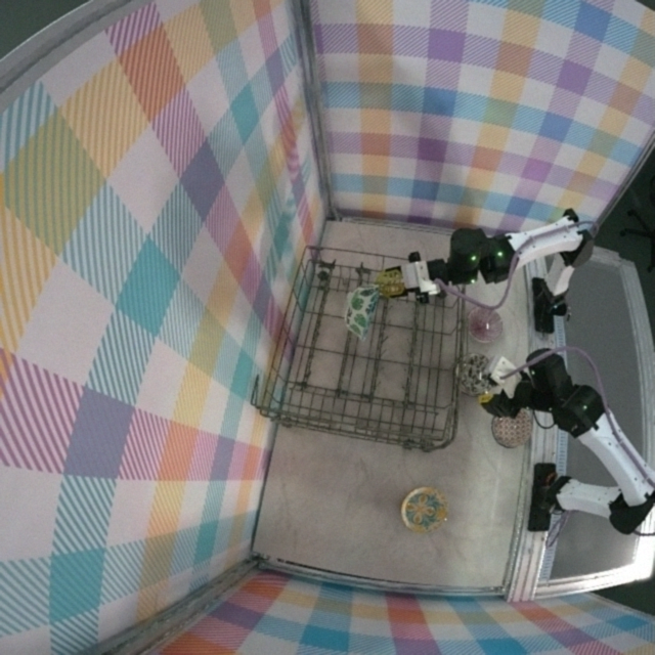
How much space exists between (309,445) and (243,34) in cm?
93.5

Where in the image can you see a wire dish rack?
(326, 275)

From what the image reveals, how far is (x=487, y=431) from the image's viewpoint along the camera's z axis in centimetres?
84.7

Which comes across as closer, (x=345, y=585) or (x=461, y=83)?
(x=461, y=83)

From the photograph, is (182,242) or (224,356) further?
(224,356)

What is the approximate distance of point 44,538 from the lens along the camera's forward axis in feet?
0.62

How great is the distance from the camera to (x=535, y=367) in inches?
20.02

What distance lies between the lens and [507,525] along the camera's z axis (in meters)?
0.73

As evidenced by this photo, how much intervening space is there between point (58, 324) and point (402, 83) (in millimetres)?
916

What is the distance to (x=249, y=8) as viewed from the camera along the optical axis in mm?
376

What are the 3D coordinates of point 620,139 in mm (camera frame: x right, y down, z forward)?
(865, -554, 624)

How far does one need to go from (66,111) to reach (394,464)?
0.94m

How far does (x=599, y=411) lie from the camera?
431 millimetres

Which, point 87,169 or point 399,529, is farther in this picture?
point 399,529

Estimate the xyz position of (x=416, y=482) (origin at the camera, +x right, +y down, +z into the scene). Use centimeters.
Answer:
(23.4, 41.0, 81.4)

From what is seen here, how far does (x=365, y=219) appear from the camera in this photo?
1.24 m

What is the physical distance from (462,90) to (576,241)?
0.49 meters

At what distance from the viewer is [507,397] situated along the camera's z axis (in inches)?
23.53
